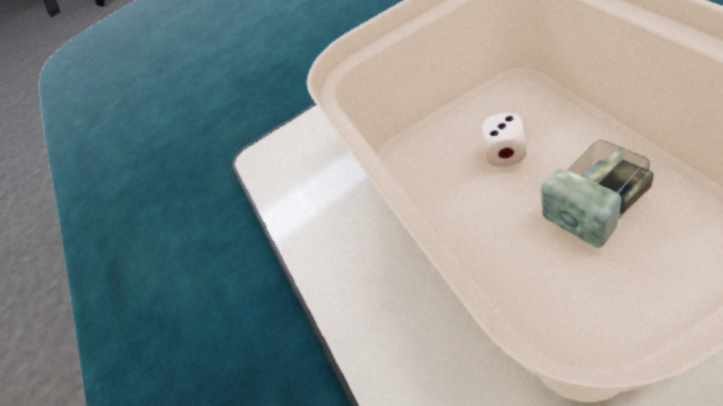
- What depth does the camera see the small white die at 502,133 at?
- 19.2 cm
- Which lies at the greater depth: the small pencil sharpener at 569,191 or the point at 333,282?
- the point at 333,282
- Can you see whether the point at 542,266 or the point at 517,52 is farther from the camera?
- the point at 517,52
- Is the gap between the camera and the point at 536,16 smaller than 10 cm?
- no
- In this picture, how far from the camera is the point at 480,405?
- 15.0 cm
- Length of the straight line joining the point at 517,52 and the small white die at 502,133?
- 6.7 cm
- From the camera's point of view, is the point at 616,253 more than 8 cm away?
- yes
